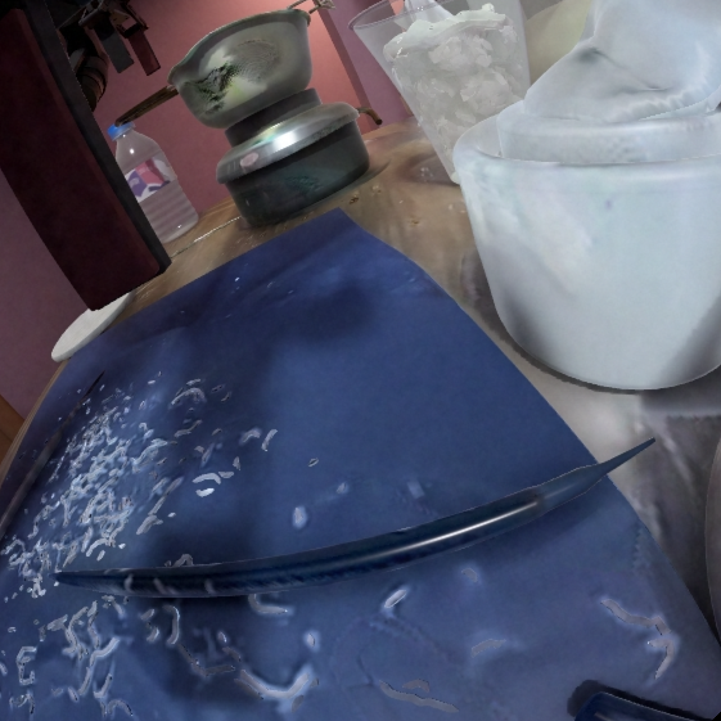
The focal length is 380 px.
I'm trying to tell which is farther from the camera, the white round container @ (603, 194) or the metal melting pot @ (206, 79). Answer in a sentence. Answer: The metal melting pot is the farther one.
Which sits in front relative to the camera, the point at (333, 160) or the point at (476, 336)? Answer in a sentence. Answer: The nearer one is the point at (476, 336).
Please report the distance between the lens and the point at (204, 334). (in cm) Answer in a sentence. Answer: The camera is 16.3 centimetres from the point at (204, 334).
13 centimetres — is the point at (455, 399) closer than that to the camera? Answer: Yes
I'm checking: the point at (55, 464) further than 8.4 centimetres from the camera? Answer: Yes
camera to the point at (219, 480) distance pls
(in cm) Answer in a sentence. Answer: I'd say 9.4 centimetres.
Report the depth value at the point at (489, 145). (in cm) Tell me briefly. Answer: Somewhere near 8.6 centimetres.
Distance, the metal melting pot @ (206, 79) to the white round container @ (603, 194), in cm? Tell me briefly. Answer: Close to 25.7 centimetres.
